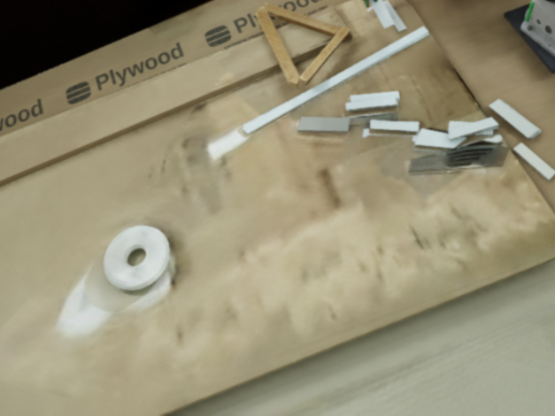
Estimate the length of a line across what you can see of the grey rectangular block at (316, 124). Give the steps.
Real size ≈ 13.2 cm
Edges: (299, 124), (348, 125)
Size in the image = √((348 - 299)² + (125 - 124)²) = 49 px
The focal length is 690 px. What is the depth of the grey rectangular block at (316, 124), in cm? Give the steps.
Depth = focal length · real size / size in the image = 690 · 13.2 / 49 = 185.9 cm
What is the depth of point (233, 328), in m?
1.568
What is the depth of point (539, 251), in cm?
152.1
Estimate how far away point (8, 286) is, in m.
1.756
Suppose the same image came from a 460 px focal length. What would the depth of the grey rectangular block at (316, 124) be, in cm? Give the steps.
Depth = focal length · real size / size in the image = 460 · 13.2 / 49 = 123.9 cm
